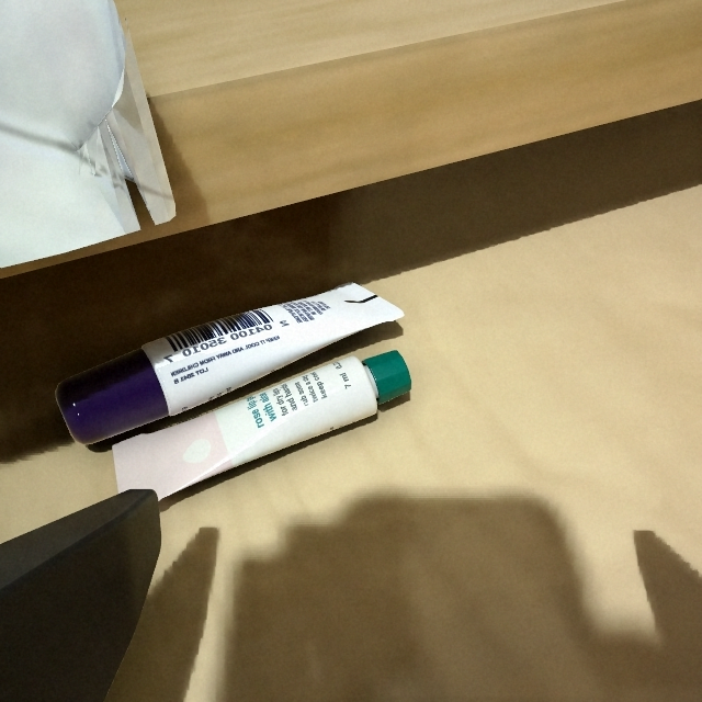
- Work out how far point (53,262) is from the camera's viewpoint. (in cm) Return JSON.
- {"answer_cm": 13.5}
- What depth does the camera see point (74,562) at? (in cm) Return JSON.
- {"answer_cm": 8.1}
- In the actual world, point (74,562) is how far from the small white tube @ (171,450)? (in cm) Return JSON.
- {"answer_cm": 7.2}
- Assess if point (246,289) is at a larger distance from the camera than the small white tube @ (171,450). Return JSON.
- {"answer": true}
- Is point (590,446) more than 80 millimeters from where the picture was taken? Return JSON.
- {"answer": true}
